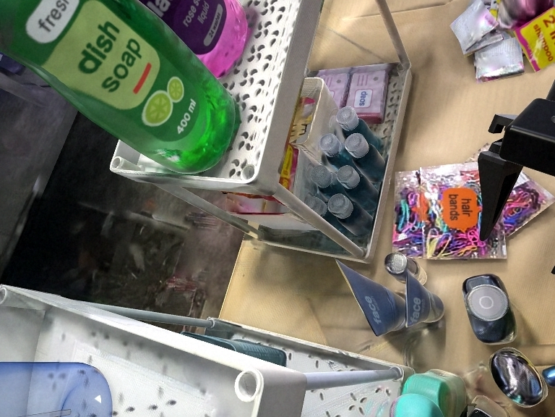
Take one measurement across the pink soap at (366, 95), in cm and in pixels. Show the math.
True size: about 5.4 cm
Opposite edges: (349, 94), (387, 98)
Size in the image = sqrt((387 - 349)^2 + (98 - 94)^2) = 38 px
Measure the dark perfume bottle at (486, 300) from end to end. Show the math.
True size: about 6.4 cm
Opposite edges: (479, 275), (499, 344)
Size in the image = sqrt((499 - 479)^2 + (344 - 275)^2) = 72 px
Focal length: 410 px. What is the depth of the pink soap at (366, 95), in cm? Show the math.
Depth = focal length * true size / size in the image = 410 * 5.4 / 38 = 58.3 cm
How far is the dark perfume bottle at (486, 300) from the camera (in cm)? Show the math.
Depth = focal length * true size / size in the image = 410 * 6.4 / 72 = 36.4 cm
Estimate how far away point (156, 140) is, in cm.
29.3
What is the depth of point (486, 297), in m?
0.354
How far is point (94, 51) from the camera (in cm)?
23.5
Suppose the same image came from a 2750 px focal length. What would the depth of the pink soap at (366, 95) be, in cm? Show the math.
Depth = focal length * true size / size in the image = 2750 * 5.4 / 38 = 390.8 cm
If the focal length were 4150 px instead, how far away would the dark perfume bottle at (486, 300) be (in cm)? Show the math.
Depth = focal length * true size / size in the image = 4150 * 6.4 / 72 = 368.9 cm
